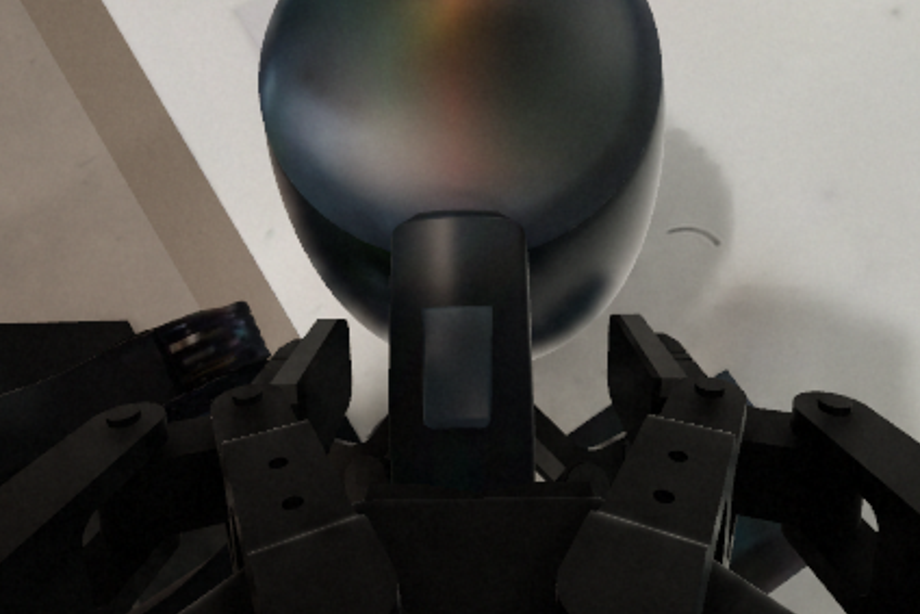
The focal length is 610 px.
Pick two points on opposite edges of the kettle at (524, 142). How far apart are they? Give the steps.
Real span ≈ 11.6 cm
Endpoints: (295, 233), (663, 87)
Span in pixels = √((663 − 295)² + (233 − 87)²) = 396 px
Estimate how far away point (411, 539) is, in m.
0.074
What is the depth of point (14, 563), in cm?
7.2
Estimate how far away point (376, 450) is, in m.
0.182
